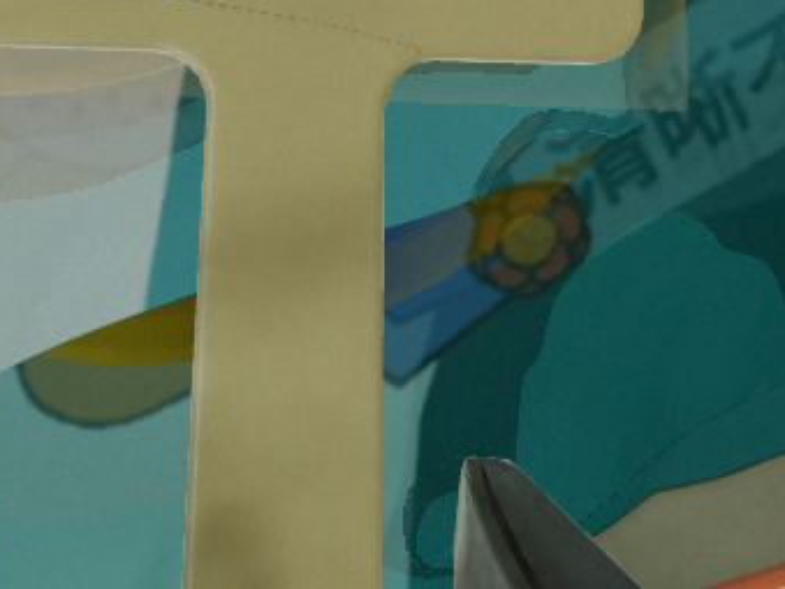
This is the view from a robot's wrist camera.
- What's the left-right and up-down distance between where the gripper is pointing and the surface at (x=253, y=175)? Reply in plain English.
- 0.2 inches to the right and 0.3 inches up in the gripper's frame.
- Under 2.1 inches from my fingertips to the surface at (x=283, y=569)?
- yes
- Aligning with the surface at (x=262, y=188). Lateral correction? Vertical correction? Answer in a sentence.
- The offset is 0.2 inches to the right and 0.3 inches up.
- what's the forward distance to the surface at (x=253, y=175) from the fingertips along the gripper's pointing direction
Tell me briefly.
- Roughly 1.7 inches.
